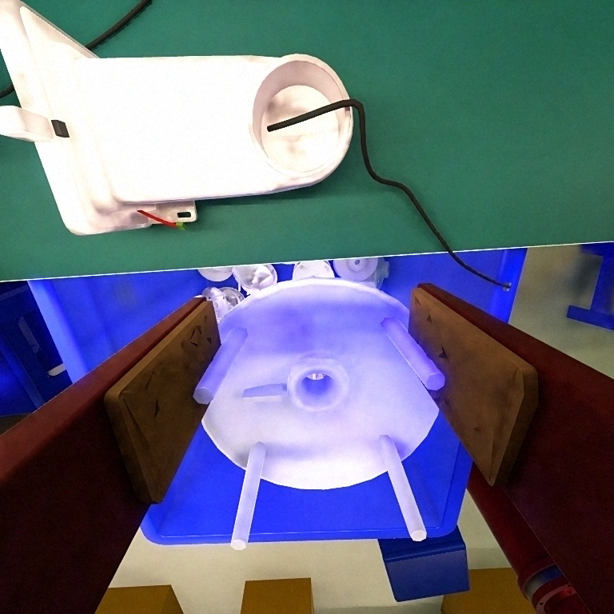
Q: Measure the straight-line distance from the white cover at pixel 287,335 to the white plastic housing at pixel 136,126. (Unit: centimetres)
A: Approximately 12.6 cm
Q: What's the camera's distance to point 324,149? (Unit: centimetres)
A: Approximately 14.7 cm
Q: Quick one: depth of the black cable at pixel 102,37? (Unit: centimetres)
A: Approximately 15.1 cm
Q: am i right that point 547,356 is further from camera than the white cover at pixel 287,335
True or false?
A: False
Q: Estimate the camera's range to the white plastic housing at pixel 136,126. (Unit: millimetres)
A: Approximately 125 mm
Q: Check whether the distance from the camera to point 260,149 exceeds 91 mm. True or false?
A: True
